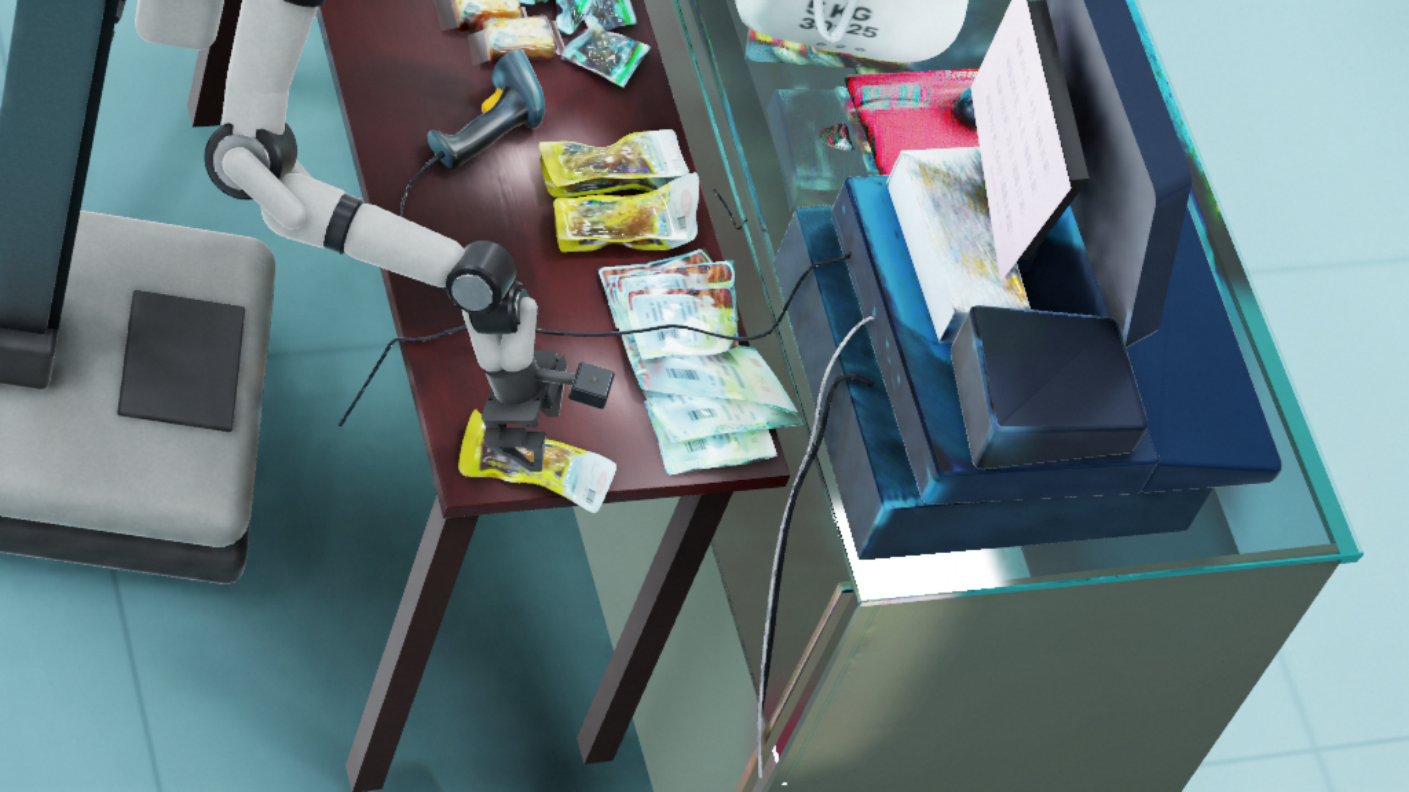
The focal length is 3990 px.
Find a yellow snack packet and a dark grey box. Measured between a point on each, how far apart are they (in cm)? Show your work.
Yellow snack packet: at (636, 151), depth ≈ 478.2 cm
Dark grey box: at (1083, 378), depth ≈ 434.5 cm
Offset in the image plane ≈ 56.6 cm
Depth offset = 478.2 − 434.5 = 43.7 cm
Total distance = √(offset in the image plane² + depth offset²) = √(56.6² + 43.7²) = 71.5 cm
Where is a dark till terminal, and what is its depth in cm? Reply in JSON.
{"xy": [1100, 208], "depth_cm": 439.5}
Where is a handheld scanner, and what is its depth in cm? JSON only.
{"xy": [513, 74], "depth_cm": 477.7}
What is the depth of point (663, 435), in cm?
460.4
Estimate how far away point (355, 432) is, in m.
5.44
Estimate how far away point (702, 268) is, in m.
4.74
